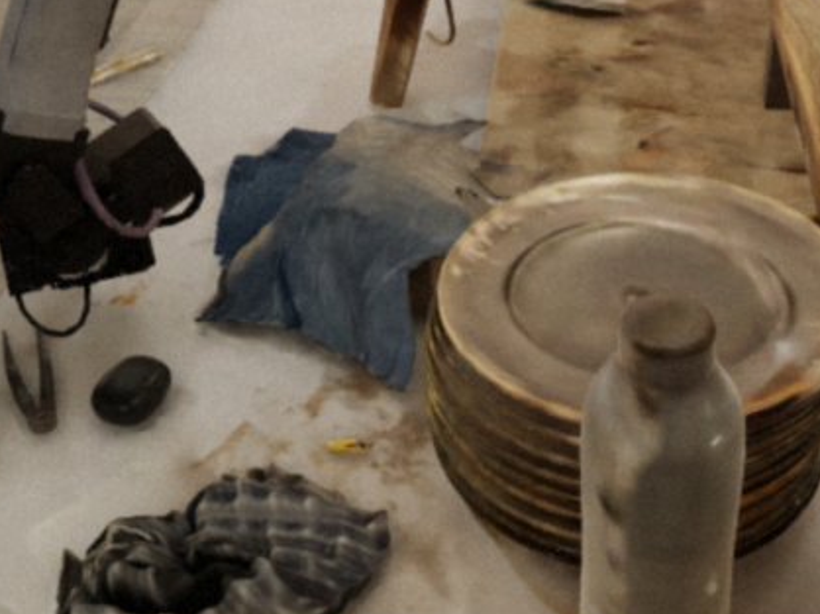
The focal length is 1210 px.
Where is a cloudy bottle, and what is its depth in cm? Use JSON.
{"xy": [679, 483], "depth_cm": 55.5}
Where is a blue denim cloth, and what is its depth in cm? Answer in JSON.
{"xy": [389, 181], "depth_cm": 107.2}
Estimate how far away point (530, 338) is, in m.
0.788
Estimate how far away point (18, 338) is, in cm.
103.8
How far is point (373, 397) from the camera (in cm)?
96.6
